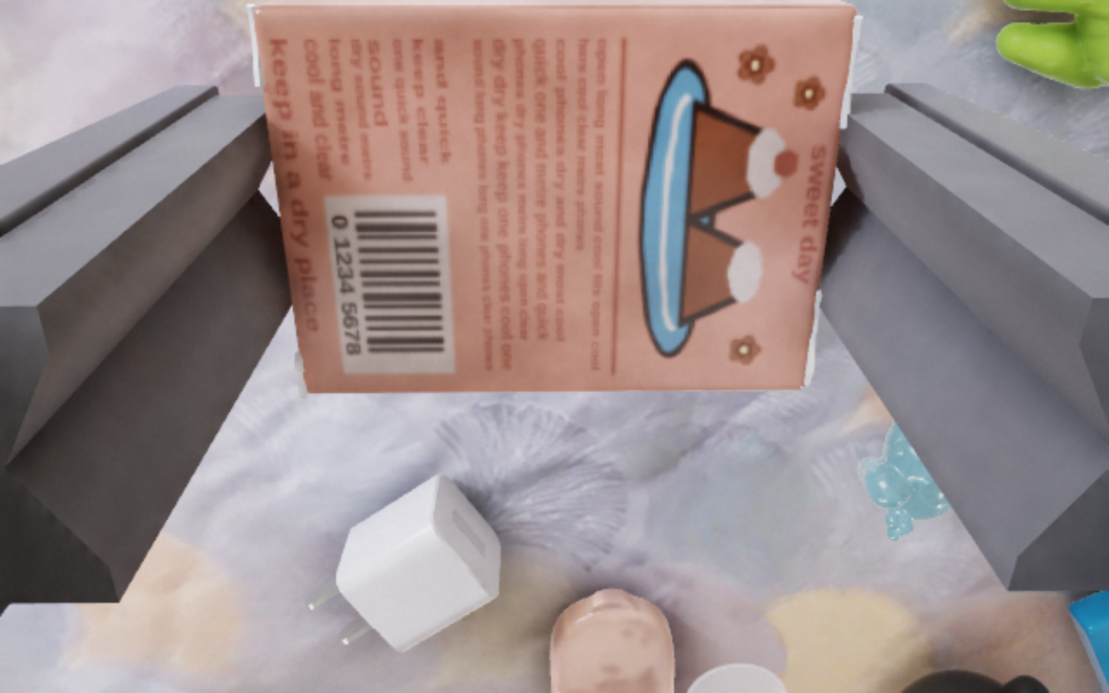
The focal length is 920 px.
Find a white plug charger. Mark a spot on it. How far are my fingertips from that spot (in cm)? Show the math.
Where the fingertips would meet: at (553, 175), depth ≈ 10.9 cm
White plug charger: at (418, 560), depth ≈ 20.6 cm
Forward = object depth - fingertip depth = 20.6 - 10.9 = 9.7 cm
Right of the fingertips ≈ -3.1 cm
Down from the fingertips ≈ 6.9 cm
Straight-line distance = √(forward² + right² + down²) = √(9.7² + (-3.1)² + 6.9²) = 12.3 cm
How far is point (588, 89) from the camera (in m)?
0.090
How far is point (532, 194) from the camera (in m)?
0.094
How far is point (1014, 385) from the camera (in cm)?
6.6
